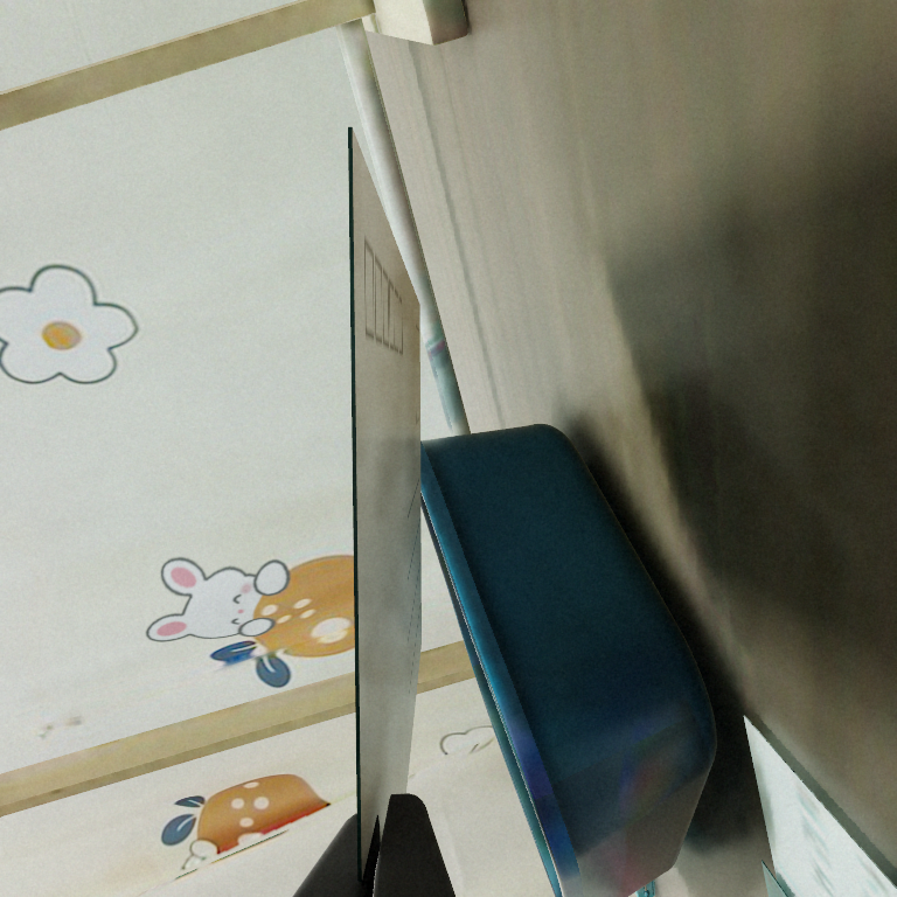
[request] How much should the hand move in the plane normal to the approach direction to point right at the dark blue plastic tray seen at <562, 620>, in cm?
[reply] The alignment correction needed for the dark blue plastic tray seen at <562, 620> in the gripper's frame is 4.1 centimetres to the right and 5.2 centimetres down.
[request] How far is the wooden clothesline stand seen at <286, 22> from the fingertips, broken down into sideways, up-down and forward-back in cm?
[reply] Approximately 6.1 centimetres to the left, 14.2 centimetres up and 29.1 centimetres forward.
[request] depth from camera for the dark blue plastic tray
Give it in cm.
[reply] Close to 23.2 centimetres.
